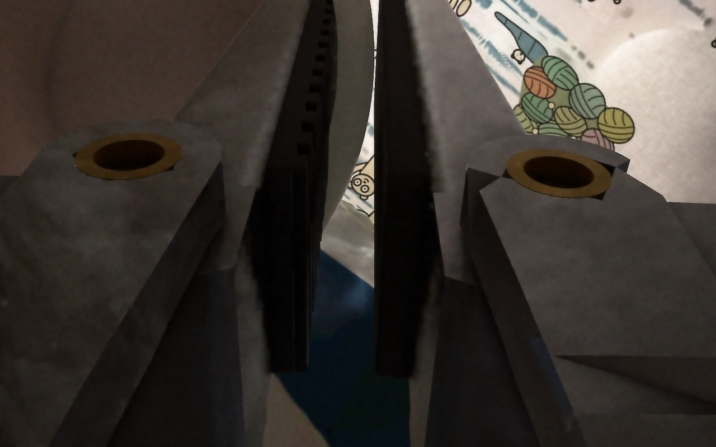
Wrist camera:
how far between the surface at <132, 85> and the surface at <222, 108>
13.0 cm.
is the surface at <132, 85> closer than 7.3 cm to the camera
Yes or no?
No.
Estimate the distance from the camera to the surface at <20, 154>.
16.5 cm.
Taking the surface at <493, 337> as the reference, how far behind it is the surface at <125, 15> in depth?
13.5 cm.
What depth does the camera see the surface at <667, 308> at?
3.1 cm.
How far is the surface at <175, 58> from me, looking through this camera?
17.8 cm.
